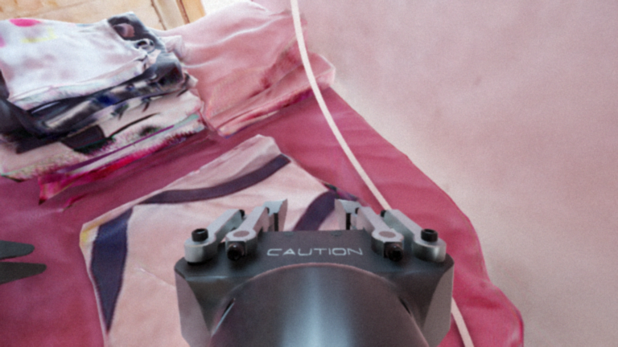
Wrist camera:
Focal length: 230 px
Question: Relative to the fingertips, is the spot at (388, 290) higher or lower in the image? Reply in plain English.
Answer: The spot at (388, 290) is lower in the image.

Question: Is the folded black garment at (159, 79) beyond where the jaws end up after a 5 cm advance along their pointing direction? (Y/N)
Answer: Y

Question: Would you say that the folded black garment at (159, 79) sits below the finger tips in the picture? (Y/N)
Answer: N.

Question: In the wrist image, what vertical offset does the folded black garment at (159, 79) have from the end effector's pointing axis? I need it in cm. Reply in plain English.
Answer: Viewed through the wrist-mounted camera, the folded black garment at (159, 79) is displaced vertically from the gripper's boresight by 12 cm up.

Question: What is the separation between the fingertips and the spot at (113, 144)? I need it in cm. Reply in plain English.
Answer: The distance from the fingertips to the spot at (113, 144) is 22 cm.

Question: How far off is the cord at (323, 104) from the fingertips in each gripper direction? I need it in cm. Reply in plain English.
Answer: The fingertips will meet the cord at (323, 104) after a gripper-frame move of 1 cm to the right, 9 cm up and 6 cm forward.

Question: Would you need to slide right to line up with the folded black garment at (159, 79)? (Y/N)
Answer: N

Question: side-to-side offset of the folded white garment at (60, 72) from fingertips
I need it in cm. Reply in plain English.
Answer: Seen from the wrist camera, the folded white garment at (60, 72) is offset from the fingertips by 27 cm to the left.

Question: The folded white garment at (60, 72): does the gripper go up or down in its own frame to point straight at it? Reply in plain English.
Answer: In the gripper frame, pointing straight at the folded white garment at (60, 72) requires the gripper to move up.

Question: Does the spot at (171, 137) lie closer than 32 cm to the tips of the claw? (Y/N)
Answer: Y

